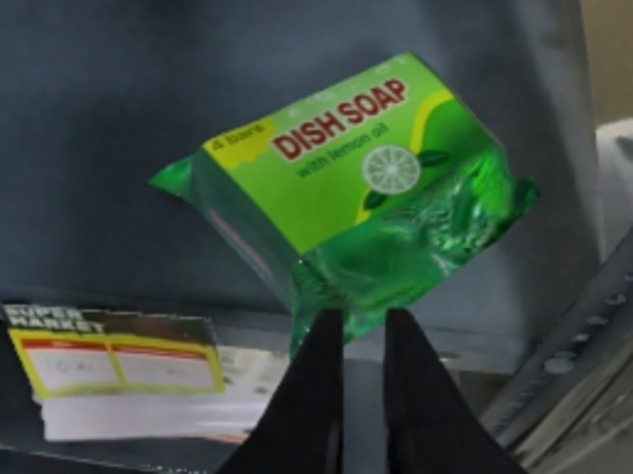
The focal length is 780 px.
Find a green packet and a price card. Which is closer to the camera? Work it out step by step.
Green packet: at (428, 192), depth ≈ 29.0 cm
Price card: at (187, 364), depth ≈ 36.5 cm
Comparison: 29.0 < 36.5
Answer: green packet
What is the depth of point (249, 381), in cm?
62.6
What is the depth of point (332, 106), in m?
0.301
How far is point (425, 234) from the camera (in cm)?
29.8
